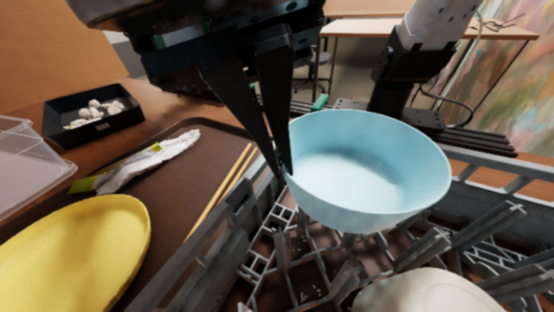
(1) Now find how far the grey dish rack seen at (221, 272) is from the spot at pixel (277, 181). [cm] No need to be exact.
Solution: About 13 centimeters apart.
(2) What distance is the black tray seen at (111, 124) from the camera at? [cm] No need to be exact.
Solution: Somewhere near 42 centimeters.
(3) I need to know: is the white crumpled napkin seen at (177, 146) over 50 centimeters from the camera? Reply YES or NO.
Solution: NO
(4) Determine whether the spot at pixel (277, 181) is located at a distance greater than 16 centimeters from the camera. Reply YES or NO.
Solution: YES
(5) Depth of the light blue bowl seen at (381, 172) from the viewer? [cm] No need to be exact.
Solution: Roughly 17 centimeters.
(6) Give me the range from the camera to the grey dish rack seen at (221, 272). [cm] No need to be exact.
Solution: Its depth is about 16 centimeters.
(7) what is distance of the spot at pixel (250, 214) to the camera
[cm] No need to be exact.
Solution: About 21 centimeters from the camera.
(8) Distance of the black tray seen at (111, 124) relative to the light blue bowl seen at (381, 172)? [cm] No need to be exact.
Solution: Roughly 56 centimeters in a straight line.
